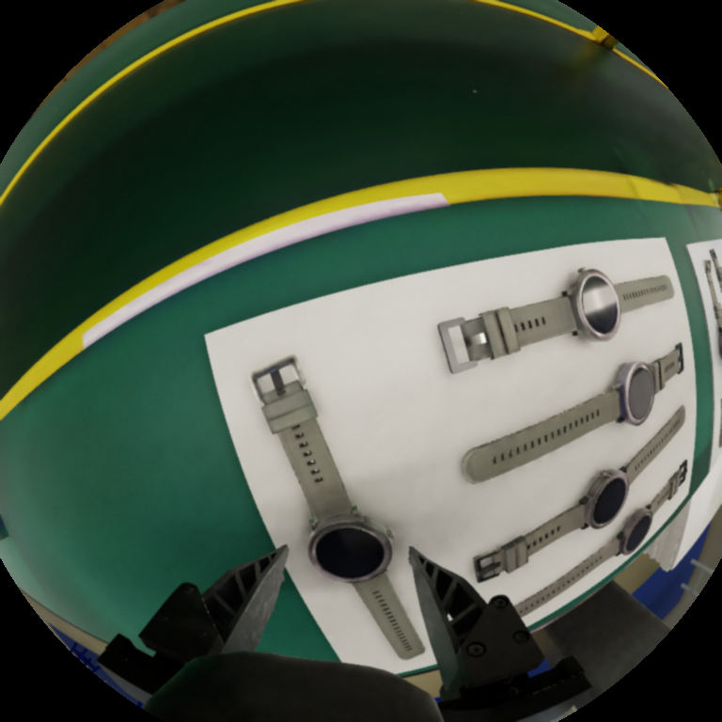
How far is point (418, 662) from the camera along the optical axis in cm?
14.1

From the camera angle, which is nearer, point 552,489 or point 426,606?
point 426,606

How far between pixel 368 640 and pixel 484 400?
20.2 cm

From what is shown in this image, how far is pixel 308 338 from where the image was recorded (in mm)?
143

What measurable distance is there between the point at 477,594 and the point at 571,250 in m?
0.20

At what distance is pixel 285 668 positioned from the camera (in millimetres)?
14

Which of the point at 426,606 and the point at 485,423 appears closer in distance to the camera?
the point at 426,606

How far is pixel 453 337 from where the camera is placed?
0.471ft

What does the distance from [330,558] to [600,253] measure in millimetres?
269

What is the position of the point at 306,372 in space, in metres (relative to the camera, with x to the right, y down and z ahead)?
(-0.028, 0.006, 0.143)

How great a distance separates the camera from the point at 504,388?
0.14m

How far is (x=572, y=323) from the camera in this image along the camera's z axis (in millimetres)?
136

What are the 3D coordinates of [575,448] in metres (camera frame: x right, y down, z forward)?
(0.142, 0.058, 0.143)

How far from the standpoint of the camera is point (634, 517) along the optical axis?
0.442 ft

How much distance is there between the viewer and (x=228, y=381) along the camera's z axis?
143mm

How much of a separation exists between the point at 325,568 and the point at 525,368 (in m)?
0.16
